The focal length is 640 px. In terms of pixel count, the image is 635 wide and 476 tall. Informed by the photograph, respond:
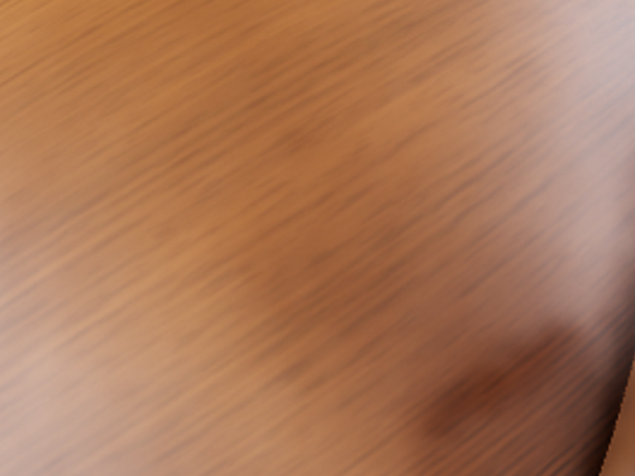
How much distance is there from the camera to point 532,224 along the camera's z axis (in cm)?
15.3

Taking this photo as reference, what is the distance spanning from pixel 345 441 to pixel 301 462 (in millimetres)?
10

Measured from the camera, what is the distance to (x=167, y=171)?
0.143 m

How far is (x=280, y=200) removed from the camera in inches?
5.70

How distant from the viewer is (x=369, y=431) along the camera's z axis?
13.4 centimetres

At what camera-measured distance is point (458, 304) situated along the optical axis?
144mm

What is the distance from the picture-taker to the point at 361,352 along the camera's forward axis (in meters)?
0.138

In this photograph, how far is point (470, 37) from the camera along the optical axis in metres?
0.166

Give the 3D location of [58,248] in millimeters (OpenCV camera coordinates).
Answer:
(-57, 2, 134)

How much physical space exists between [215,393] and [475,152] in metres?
0.085

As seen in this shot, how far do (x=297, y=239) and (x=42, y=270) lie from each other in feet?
0.189

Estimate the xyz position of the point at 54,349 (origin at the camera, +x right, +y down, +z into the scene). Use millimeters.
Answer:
(-56, 24, 128)

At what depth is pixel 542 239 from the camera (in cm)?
15.2

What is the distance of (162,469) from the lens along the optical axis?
0.410 feet

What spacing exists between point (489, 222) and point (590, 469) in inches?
2.54

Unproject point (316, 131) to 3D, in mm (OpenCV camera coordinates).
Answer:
(0, -25, 151)
